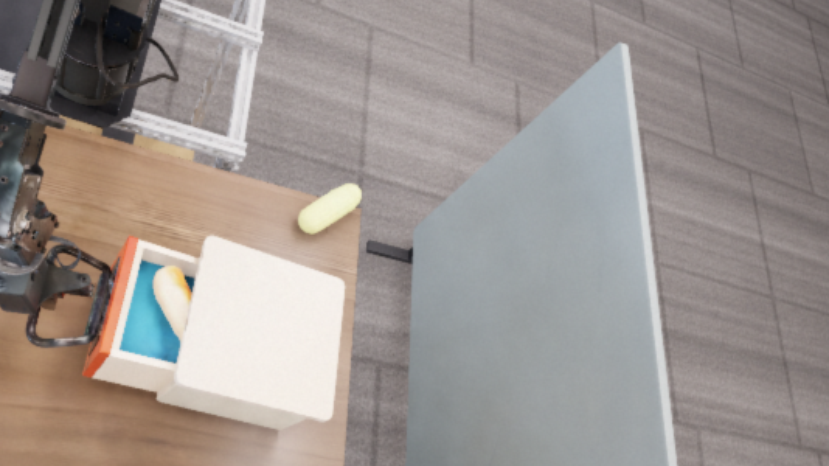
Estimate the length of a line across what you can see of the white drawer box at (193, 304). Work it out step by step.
Actual size: about 17.1 cm
Edges: (170, 404), (210, 236)
Size in pixels = sqrt((210 - 170)^2 + (404 - 236)^2) = 173 px
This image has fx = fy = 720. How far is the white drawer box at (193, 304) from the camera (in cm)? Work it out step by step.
Depth = focal length * actual size / size in pixels = 720 * 17.1 / 173 = 71.2 cm
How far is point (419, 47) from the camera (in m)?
2.109
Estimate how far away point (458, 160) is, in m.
2.014
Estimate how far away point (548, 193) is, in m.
1.288
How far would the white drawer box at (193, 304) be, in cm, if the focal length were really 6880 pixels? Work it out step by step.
Depth = focal length * actual size / size in pixels = 6880 * 17.1 / 173 = 680.0 cm
